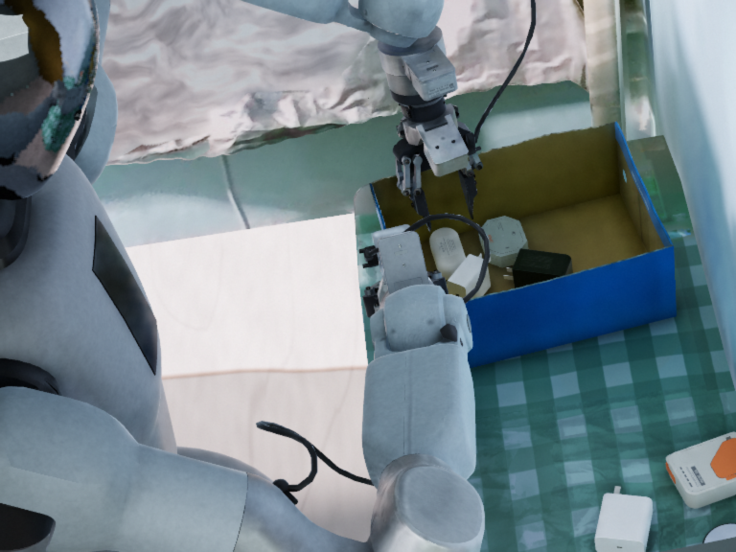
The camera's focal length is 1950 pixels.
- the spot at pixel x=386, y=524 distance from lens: 5.3 feet
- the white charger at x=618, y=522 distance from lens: 6.7 feet
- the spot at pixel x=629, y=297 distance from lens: 7.3 feet
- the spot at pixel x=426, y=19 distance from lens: 7.0 feet
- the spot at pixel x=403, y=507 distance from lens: 5.3 feet
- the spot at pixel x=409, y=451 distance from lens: 5.7 feet
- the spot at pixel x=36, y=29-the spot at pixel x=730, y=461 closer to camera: the spot at pixel x=36, y=29
